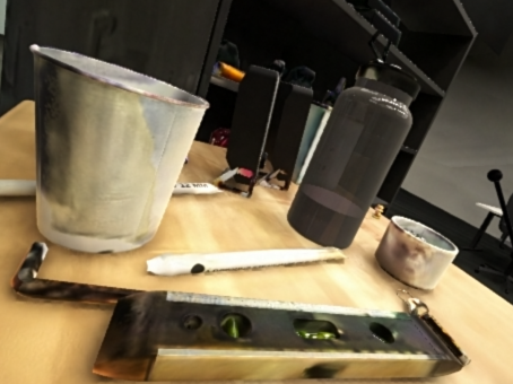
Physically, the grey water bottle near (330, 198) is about 19 cm in length.
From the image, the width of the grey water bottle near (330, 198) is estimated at 9 cm.
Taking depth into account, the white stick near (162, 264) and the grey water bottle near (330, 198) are 19 cm apart.
